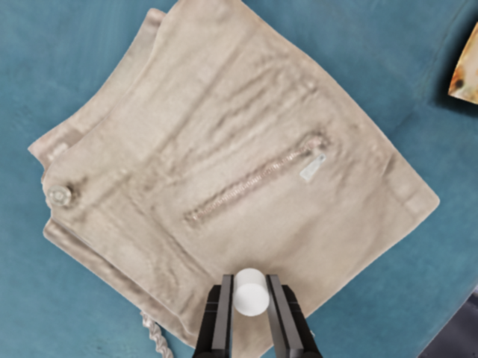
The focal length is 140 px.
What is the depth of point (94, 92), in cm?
11.7
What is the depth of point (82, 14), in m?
0.11
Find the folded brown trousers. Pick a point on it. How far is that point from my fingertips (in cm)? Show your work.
Where the fingertips would meet: pixel (250, 296), depth ≈ 8.3 cm
Folded brown trousers: pixel (264, 150), depth ≈ 10.0 cm
Ahead = object depth − fingertip depth = 10.0 − 8.3 = 1.7 cm
Right of the fingertips ≈ 1.1 cm
Down from the fingertips ≈ -9.1 cm
Total distance = √(ahead² + right² + down²) = √(1.7² + 1.1² + (-9.1)²) = 9.3 cm
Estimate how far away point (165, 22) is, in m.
0.09
